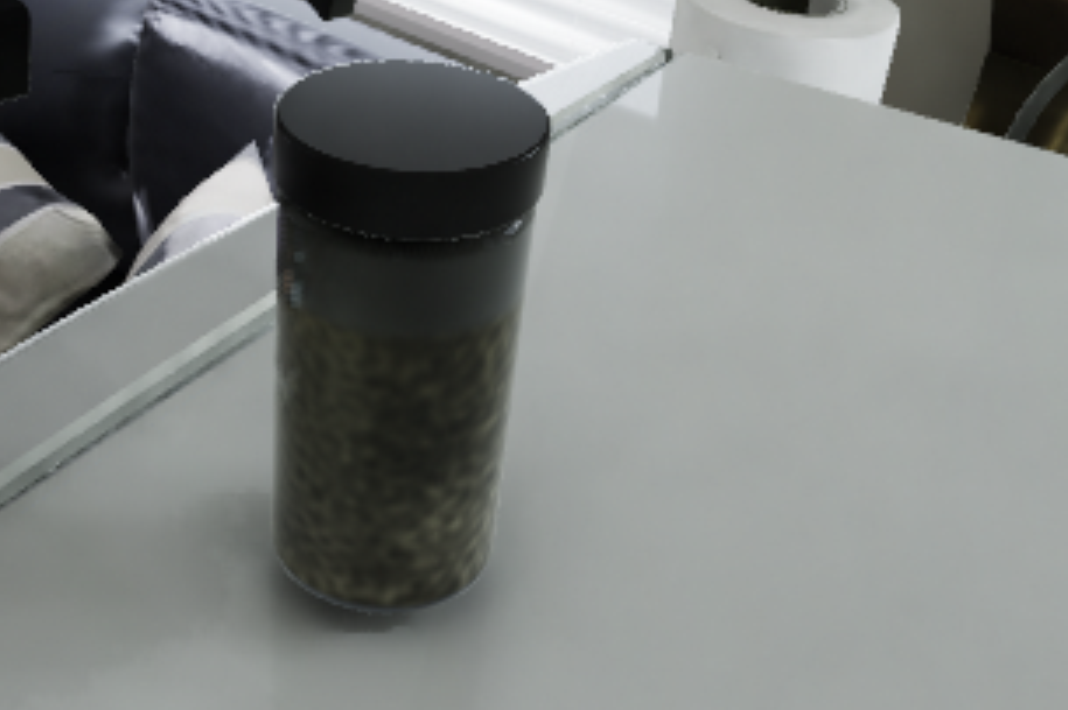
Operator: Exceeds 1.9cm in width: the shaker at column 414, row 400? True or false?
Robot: true
